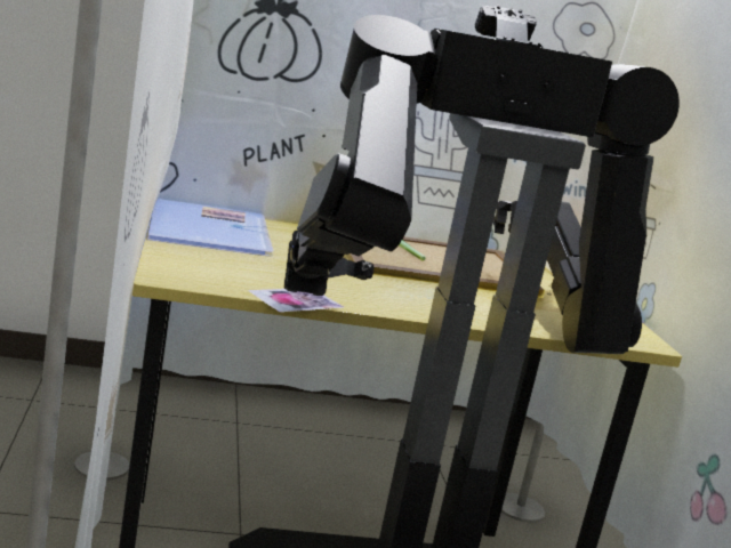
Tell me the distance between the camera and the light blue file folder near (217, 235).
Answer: In camera coordinates, the light blue file folder near (217, 235) has a depth of 1.89 m.
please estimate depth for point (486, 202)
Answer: By my estimate, point (486, 202) is 1.34 m from the camera.
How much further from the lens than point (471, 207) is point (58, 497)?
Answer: Subtracting the depth of point (471, 207) from that of point (58, 497) gives 0.88 m.
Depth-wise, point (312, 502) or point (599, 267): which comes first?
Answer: Of point (599, 267) and point (312, 502), the one nearer the lens is point (599, 267).
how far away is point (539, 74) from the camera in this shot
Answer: Point (539, 74) sits 1.39 m from the camera.
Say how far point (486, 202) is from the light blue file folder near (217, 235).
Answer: Point (486, 202) and the light blue file folder near (217, 235) are 0.73 m apart.
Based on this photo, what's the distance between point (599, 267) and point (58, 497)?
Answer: From point (599, 267) to point (58, 497) it is 1.43 m.
